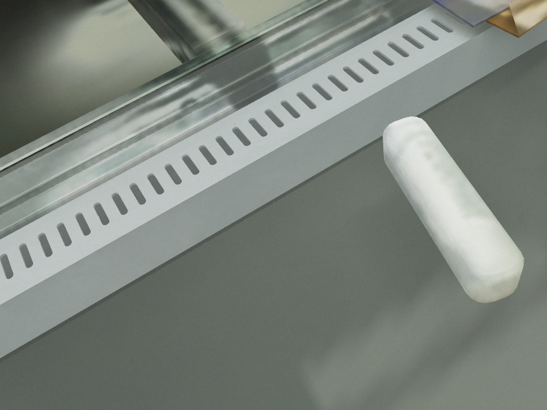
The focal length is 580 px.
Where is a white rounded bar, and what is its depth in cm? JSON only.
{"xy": [463, 236], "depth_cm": 22.9}
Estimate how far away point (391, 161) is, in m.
0.272
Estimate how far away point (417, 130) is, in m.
0.266
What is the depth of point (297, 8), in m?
0.388
